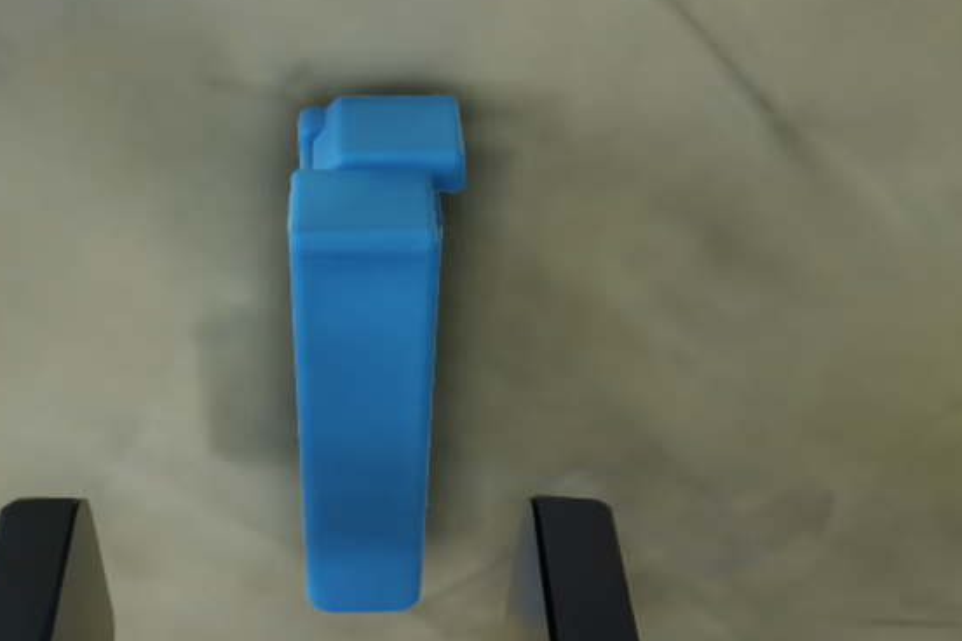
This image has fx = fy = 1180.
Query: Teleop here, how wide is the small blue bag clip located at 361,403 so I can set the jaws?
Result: 1.2 cm
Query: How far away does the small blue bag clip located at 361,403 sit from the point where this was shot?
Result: 10.2 cm
